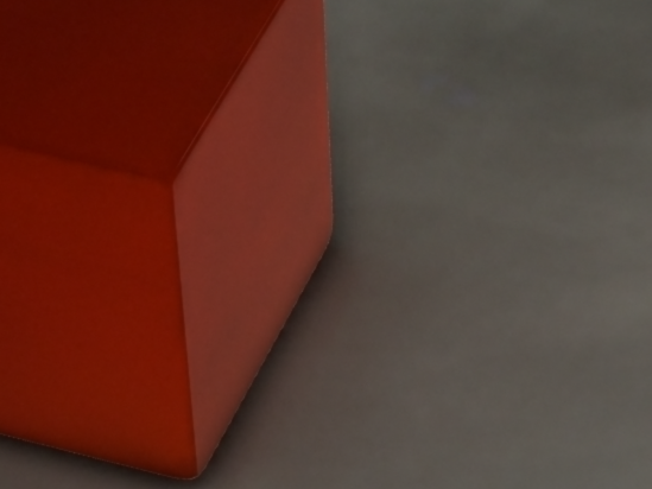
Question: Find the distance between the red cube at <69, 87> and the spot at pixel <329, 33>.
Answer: About 92mm.

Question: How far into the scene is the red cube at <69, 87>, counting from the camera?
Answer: About 390mm.

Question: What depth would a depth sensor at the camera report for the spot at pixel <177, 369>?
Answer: About 398mm.

